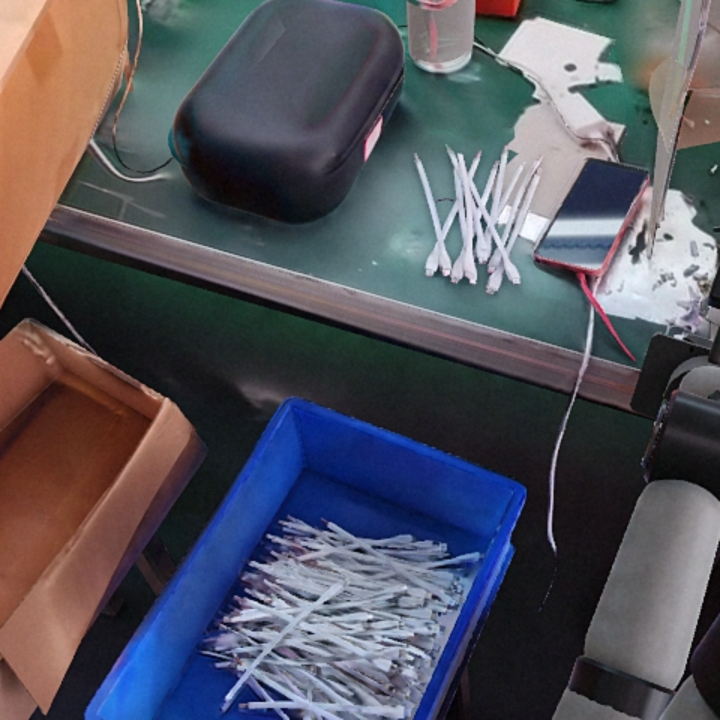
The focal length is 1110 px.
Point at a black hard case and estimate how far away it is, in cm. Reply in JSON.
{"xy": [293, 132], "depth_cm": 116.8}
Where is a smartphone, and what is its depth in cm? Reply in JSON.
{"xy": [594, 231], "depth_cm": 118.1}
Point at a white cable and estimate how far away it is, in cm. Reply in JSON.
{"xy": [512, 269], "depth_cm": 116.5}
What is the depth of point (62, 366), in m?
1.294
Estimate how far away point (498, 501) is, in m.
1.226
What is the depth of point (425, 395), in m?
1.995
